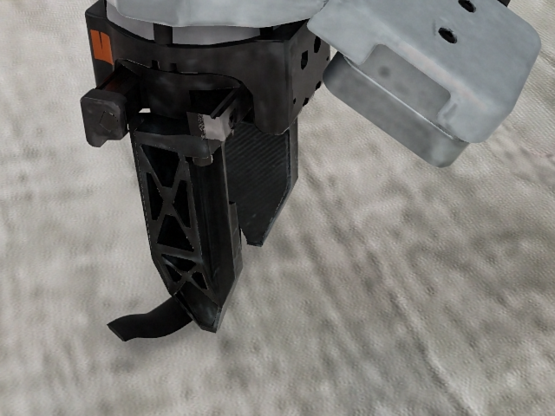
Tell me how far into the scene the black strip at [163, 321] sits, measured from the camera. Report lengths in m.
0.349 meters

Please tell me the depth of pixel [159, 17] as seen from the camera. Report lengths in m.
0.277 meters

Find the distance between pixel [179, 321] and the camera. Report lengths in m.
0.350 meters

